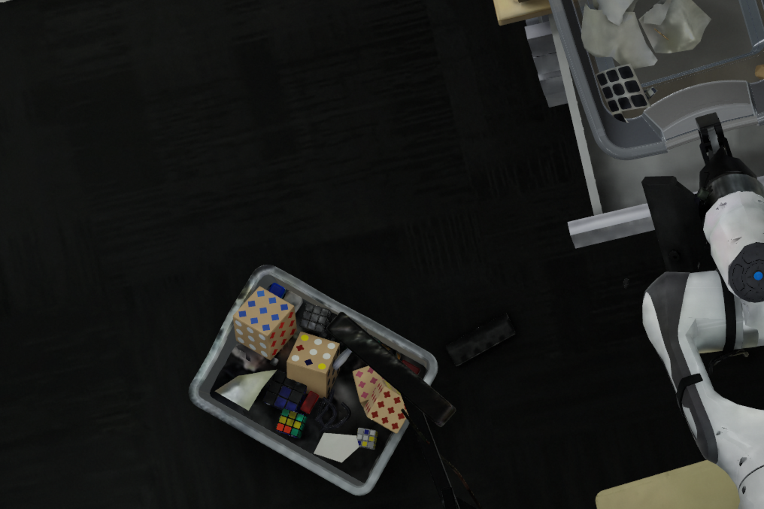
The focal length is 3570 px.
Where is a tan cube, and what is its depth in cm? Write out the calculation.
Pixel: (268, 323)
Opposite edges: (243, 303), (286, 342)
Size in pixels = sqrt((286 - 243)**2 + (342 - 303)**2) = 58 px
Physical size ~ 9.4 cm
Depth = focal length * physical size / size in pixels = 3570 * 9.4 / 58 = 578.6 cm
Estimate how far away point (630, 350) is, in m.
5.591
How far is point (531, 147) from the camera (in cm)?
565.6
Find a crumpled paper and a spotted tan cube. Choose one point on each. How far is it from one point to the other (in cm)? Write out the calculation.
Crumpled paper: pixel (686, 18), depth ~ 477.6 cm
Spotted tan cube: pixel (310, 355), depth ~ 549.9 cm
Gap across the image ~ 73.1 cm
Depth gap = 549.9 - 477.6 = 72.3 cm
Distance = sqrt(gap across the image**2 + depth gap**2) = sqrt(73.1**2 + 72.3**2) = 102.8 cm
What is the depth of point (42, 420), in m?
5.644
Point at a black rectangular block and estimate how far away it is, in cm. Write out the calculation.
Pixel: (488, 332)
Opposite edges: (450, 356), (511, 323)
Size in pixels = sqrt((511 - 450)**2 + (356 - 323)**2) = 69 px
Physical size ~ 10.9 cm
Depth = focal length * physical size / size in pixels = 3570 * 10.9 / 69 = 564.0 cm
